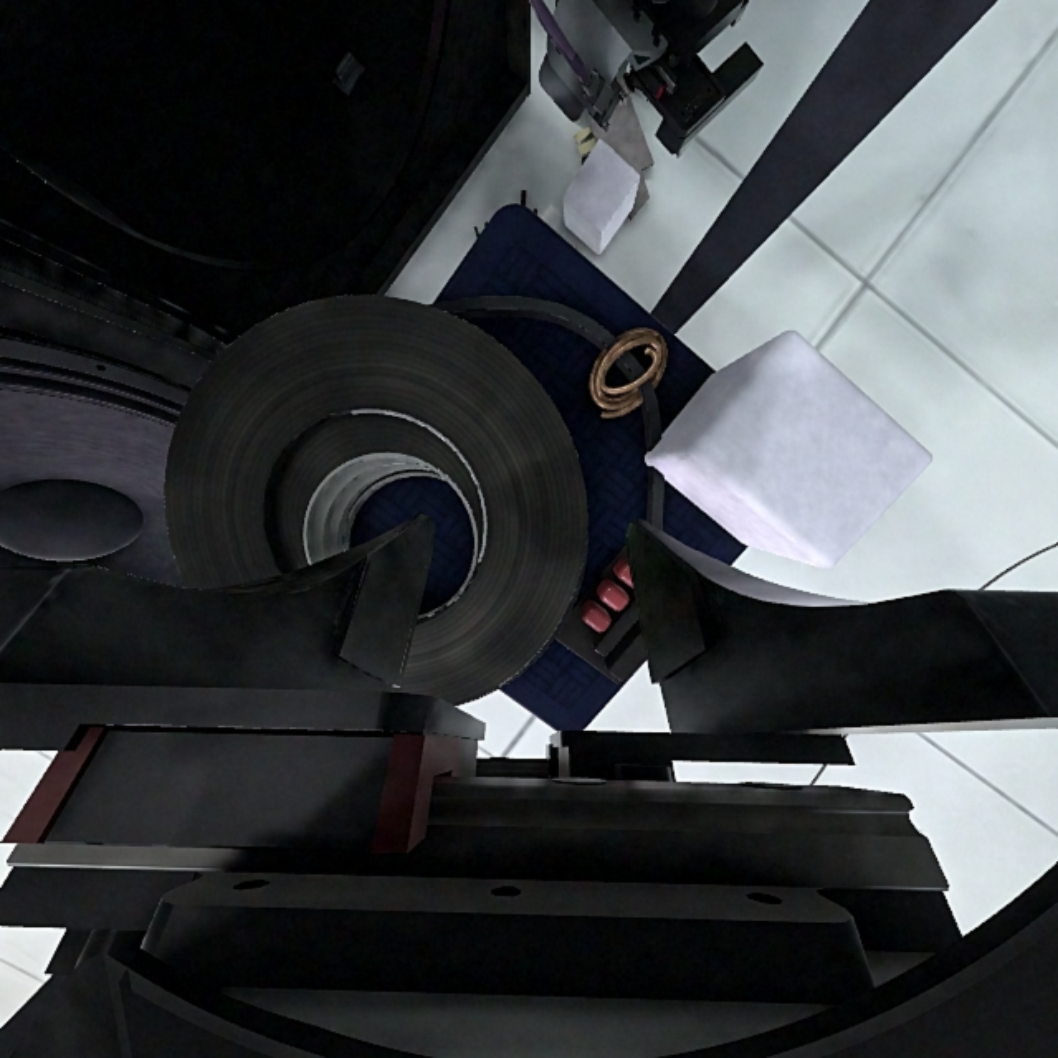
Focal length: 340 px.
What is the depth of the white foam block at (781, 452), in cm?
16.0
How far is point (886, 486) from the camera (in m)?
0.150
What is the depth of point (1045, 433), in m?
0.546
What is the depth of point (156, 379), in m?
0.308
